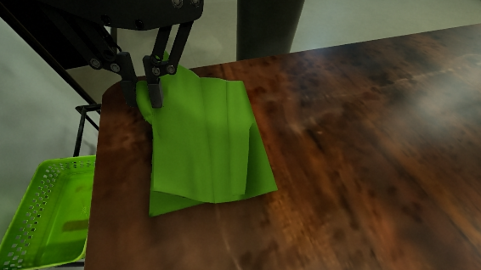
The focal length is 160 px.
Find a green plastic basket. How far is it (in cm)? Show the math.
Location: (56, 241)
Edges: (36, 269), (47, 159)
Apparent size = √((47 − 36)² + (269 − 159)²) = 111 px
True size ≈ 26.7 cm
Distance from the camera = focal length × true size / apparent size = 160 × 26.7 / 111 = 38.5 cm
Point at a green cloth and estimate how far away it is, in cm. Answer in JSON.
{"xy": [212, 164], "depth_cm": 16.8}
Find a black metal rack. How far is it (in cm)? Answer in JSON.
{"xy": [81, 108], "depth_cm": 64.7}
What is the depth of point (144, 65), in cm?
11.3
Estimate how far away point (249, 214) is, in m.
0.157
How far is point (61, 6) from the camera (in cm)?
8.3
